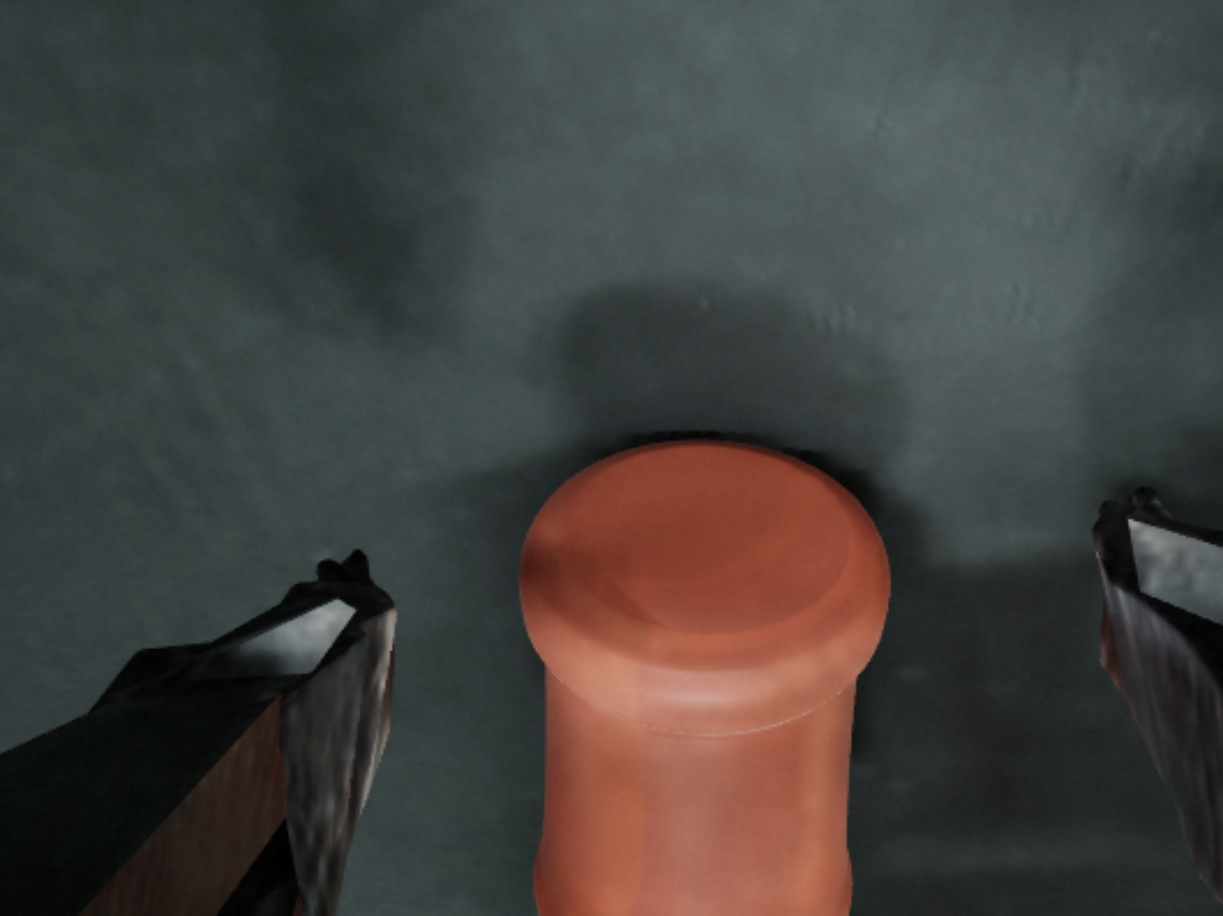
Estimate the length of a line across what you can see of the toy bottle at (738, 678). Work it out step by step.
True span ≈ 2.5 cm
Edges: (544, 678), (856, 678)
Apparent span = 856 - 544 = 312 px
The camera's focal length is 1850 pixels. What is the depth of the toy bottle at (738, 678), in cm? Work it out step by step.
Depth = focal length * true span / apparent span = 1850 * 2.5 / 312 = 14.8 cm
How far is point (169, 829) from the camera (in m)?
0.100
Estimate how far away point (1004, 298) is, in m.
0.144
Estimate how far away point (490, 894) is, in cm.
20.5
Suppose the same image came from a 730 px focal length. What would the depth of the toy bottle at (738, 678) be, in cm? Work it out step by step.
Depth = focal length * true span / apparent span = 730 * 2.5 / 312 = 5.8 cm
